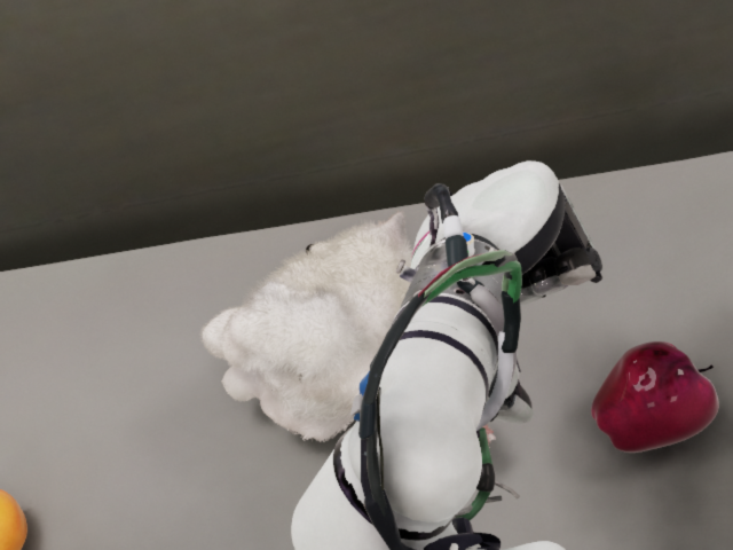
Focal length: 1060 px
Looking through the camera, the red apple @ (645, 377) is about 74.1 centimetres away.
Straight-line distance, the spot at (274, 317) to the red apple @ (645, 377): 26.7 centimetres.
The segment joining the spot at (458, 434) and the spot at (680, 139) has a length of 84.8 centimetres.
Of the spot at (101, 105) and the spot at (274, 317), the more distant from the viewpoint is the spot at (101, 105).
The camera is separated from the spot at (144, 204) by 123.3 centimetres.
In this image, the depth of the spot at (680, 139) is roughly 119.1 centimetres.
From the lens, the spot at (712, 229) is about 88.1 centimetres away.
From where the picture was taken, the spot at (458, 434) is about 43.4 centimetres away.
